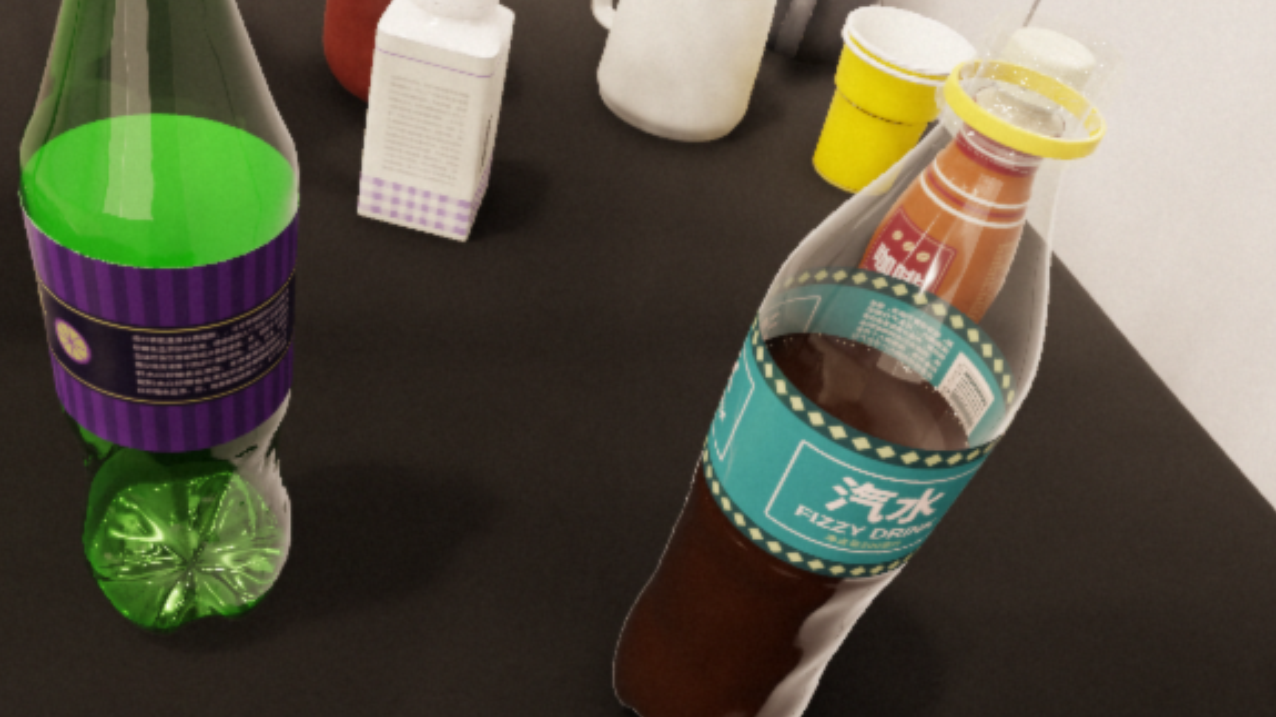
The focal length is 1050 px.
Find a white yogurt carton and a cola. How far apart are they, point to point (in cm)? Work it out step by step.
White yogurt carton: at (456, 9), depth ≈ 44.4 cm
Cola: at (859, 458), depth ≈ 22.9 cm
Difference across the image ≈ 20.5 cm
Depth difference = 44.4 − 22.9 = 21.5 cm
Total distance = √(difference across the image² + depth difference²) = √(20.5² + 21.5²) = 29.7 cm
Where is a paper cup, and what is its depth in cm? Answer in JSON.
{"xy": [888, 36], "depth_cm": 61.4}
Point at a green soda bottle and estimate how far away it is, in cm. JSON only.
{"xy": [180, 349], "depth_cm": 24.5}
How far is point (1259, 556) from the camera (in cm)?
46.5
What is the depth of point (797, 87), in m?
0.71
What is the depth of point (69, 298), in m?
0.24
